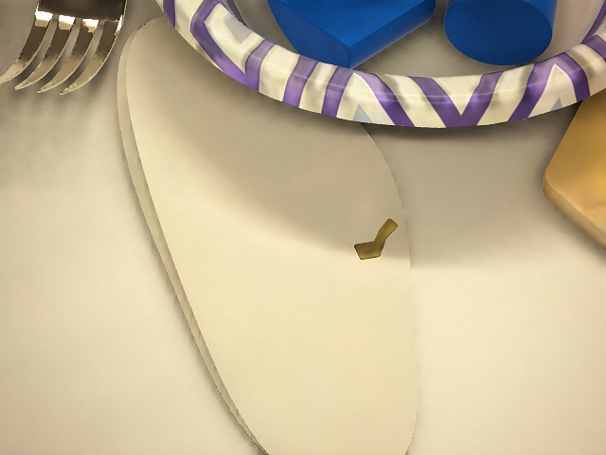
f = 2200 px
For this image, is the metal fork at <64, 13> less than 320 mm away from the camera? (yes/no) no
For this image, is the spot at <371, 392> less than 710 mm away from the camera? (yes/no) yes
For this image, is the spot at <146, 56> less than 1300 mm away from the camera? (yes/no) yes
For this image, is the spot at <29, 396> less than 900 mm away from the camera? (yes/no) yes
For this image, is the spot at <264, 255> less than 1000 mm away from the camera? (yes/no) yes
For this image, is the spot at <588, 376> less than 400 mm away from the camera? (yes/no) no
